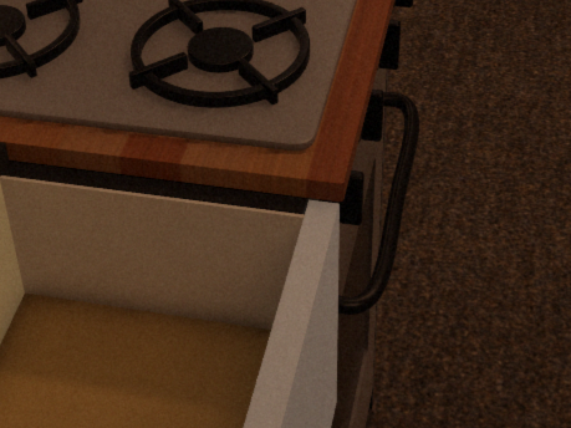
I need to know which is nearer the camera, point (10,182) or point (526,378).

Point (10,182)

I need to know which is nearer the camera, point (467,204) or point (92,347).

Point (92,347)

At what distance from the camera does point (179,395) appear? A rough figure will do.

58 cm

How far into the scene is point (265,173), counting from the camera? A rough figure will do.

56 cm

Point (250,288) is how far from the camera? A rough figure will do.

59 cm

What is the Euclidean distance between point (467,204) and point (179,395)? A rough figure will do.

79 cm

